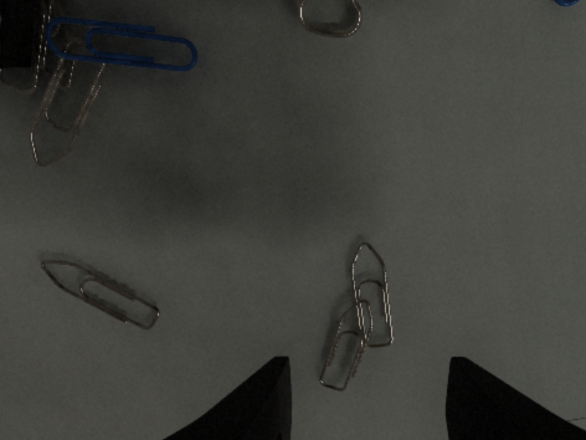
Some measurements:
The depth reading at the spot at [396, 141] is 0.112 m.
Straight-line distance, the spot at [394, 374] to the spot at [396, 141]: 0.064 m.
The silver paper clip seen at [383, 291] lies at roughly 0.123 m from the camera.
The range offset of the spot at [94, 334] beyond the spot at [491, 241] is 0.020 m.
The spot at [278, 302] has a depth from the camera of 0.130 m.
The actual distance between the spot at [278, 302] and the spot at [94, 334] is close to 0.050 m.
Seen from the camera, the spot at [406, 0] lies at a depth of 0.102 m.
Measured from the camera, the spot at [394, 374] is 0.134 m away.
